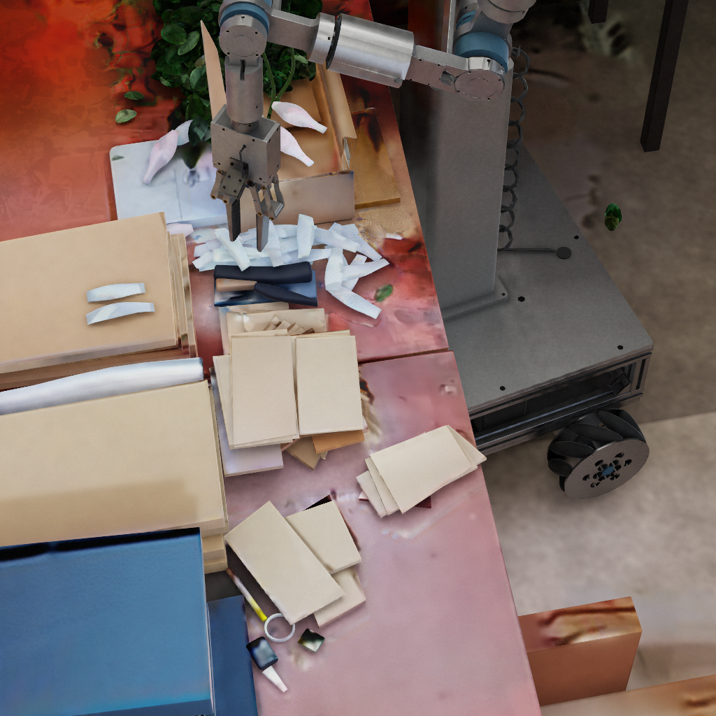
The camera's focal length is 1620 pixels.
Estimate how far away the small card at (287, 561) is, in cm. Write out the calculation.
Real size ≈ 7.8 cm
Edge pixels: (259, 584), (307, 547)
Size in the image = √((307 − 259)² + (584 − 547)²) = 61 px
Depth = focal length × real size ÷ size in the image = 1620 × 7.8 ÷ 61 = 207.1 cm
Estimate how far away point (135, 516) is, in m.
1.996
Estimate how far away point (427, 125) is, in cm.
254.3
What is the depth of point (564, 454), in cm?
294.2
